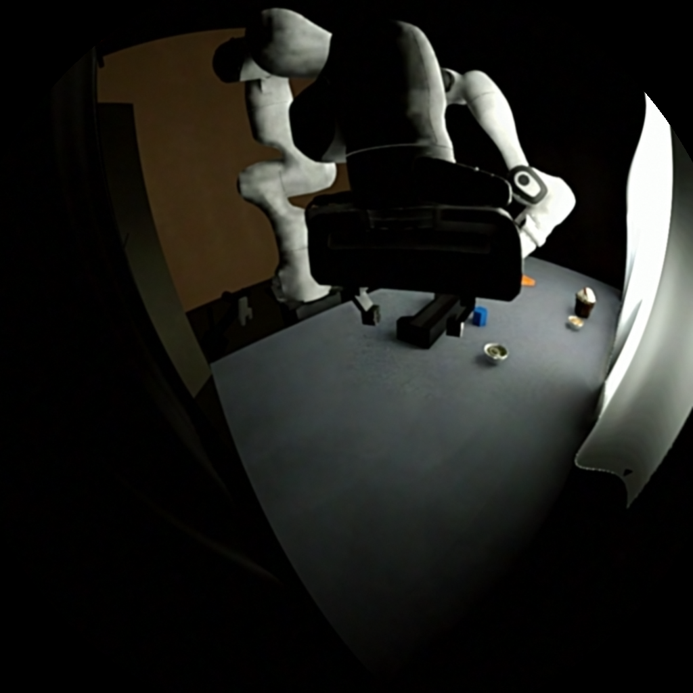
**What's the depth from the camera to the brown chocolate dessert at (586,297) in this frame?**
46.3 cm

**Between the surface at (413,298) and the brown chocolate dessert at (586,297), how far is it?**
45.3 cm

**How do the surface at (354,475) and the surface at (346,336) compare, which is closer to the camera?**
the surface at (354,475)

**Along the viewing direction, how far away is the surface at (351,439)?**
34.0 cm

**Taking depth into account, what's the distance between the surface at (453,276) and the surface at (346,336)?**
36.3 cm

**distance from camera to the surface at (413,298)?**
66.0 cm

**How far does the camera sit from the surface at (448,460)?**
29.1 cm

